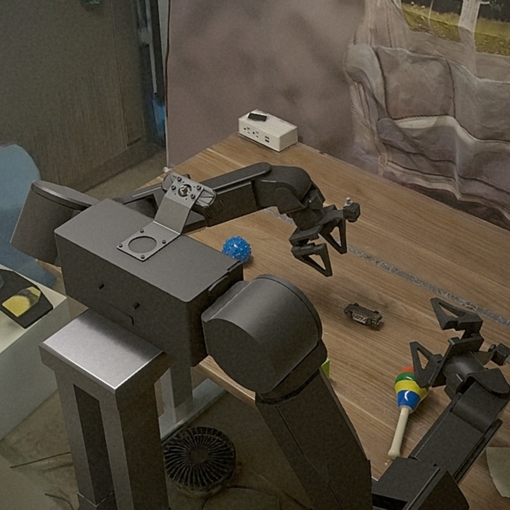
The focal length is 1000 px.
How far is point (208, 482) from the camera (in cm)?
270.7
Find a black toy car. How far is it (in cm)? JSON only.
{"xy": [373, 319], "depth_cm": 193.1}
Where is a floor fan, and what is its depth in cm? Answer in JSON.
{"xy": [201, 455], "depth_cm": 274.1}
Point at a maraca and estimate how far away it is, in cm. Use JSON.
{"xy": [405, 379], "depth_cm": 175.5}
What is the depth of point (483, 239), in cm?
213.6
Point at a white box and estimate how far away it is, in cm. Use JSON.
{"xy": [264, 133], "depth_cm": 249.0}
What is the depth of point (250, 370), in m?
1.286
